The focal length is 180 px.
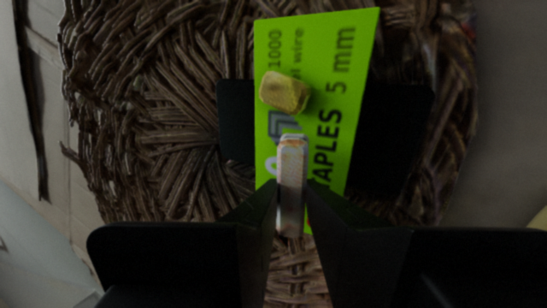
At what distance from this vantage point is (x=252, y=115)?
16.9 centimetres

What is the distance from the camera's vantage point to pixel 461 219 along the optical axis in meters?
0.159

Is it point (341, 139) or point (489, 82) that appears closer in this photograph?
point (341, 139)

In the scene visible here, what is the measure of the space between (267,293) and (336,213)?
21.5 centimetres

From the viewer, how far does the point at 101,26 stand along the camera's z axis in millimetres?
182

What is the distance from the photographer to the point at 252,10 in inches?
6.11

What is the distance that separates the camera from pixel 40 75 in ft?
1.014

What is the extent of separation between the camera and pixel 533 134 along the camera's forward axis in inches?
5.17

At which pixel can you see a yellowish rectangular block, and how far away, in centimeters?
(285, 97), 9.9 centimeters

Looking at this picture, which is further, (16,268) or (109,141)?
(16,268)

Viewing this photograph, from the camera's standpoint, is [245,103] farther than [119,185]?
No

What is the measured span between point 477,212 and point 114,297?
23.4 centimetres

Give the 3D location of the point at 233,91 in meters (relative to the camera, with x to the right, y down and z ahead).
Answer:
(-0.036, -0.057, 0.169)

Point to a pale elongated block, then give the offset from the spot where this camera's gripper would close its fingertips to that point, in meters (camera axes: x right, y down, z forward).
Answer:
(291,157), offset (-0.001, -0.018, -0.017)

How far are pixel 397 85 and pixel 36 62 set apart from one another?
0.517 meters

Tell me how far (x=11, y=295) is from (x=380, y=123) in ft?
4.652

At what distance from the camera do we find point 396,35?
119 millimetres

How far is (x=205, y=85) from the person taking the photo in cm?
19.2

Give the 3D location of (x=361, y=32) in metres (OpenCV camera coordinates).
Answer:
(0.042, -0.058, 0.088)
